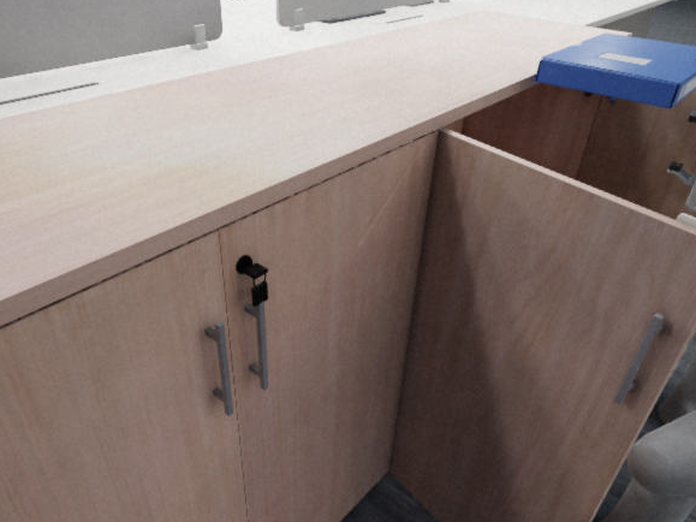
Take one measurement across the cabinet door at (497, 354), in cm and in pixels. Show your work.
Actual span ≈ 42.2 cm
Edge pixels: (412, 309), (639, 431)
Apparent span = √((639 − 412)² + (431 − 309)²) = 258 px
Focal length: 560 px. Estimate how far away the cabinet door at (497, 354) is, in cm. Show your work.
Distance = focal length × actual span / apparent span = 560 × 42.2 / 258 = 91.6 cm
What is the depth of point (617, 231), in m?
0.673
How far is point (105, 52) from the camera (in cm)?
148.8
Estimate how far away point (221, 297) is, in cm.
62.8
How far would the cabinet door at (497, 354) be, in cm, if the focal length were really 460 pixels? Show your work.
Distance = focal length × actual span / apparent span = 460 × 42.2 / 258 = 75.2 cm
